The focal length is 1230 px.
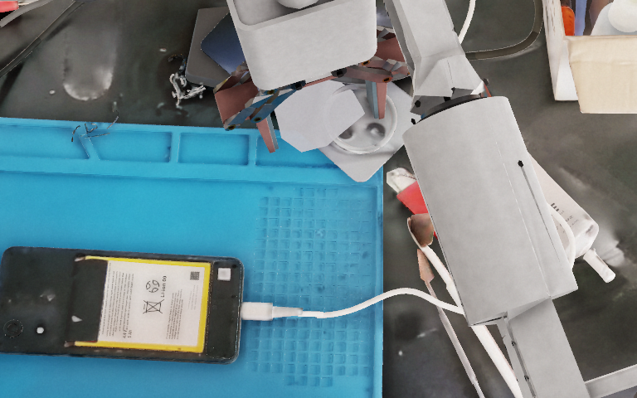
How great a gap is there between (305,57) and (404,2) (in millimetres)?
196

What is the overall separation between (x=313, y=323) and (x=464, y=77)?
325 millimetres

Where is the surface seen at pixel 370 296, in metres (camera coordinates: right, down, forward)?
(0.036, 0.068, 0.856)

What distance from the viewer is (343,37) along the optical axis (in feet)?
2.483

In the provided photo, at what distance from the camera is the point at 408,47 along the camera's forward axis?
0.578 metres

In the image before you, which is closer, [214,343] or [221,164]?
[214,343]

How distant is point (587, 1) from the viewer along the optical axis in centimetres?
96.0

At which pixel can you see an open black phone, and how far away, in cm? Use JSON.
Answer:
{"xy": [140, 320], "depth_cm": 83.7}

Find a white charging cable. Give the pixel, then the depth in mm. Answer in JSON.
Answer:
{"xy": [402, 290], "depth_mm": 825}

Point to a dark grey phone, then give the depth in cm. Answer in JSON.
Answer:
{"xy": [210, 75], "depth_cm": 92.2}

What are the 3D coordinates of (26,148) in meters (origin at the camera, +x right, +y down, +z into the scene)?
(-0.213, -0.037, 0.898)

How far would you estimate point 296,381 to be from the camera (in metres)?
0.830

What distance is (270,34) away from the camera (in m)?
0.727

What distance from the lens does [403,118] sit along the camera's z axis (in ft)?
2.959

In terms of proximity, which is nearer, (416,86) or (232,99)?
(416,86)

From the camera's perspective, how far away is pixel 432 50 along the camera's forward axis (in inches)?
22.54

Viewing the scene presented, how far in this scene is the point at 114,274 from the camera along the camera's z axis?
0.850m

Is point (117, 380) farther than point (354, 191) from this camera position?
No

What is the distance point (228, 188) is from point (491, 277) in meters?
0.373

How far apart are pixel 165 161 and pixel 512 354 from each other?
0.401 m
